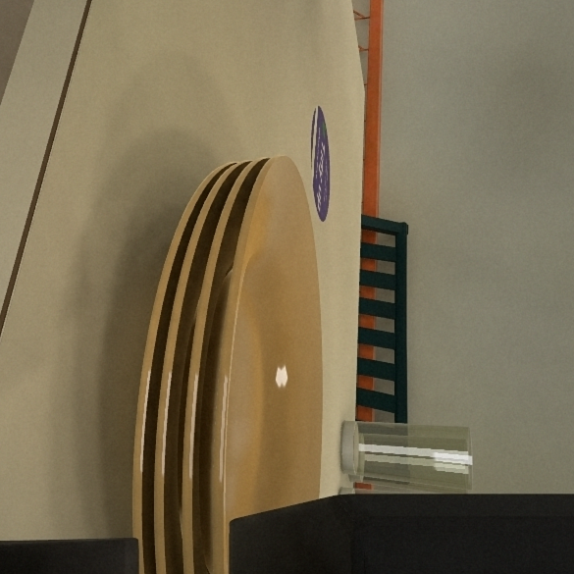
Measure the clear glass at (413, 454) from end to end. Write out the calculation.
Physical size ~ 14.6 cm
Edges: (339, 451), (472, 458)
Size in the image = sqrt((472 - 339)**2 + (458 - 451)**2) = 133 px
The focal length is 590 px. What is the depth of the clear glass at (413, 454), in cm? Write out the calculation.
Depth = focal length * physical size / size in the image = 590 * 14.6 / 133 = 64.8 cm
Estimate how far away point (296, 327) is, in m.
0.327
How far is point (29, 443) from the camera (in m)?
0.160
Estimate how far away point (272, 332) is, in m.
0.317
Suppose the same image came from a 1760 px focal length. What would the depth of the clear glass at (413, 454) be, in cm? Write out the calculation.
Depth = focal length * physical size / size in the image = 1760 * 14.6 / 133 = 193.2 cm
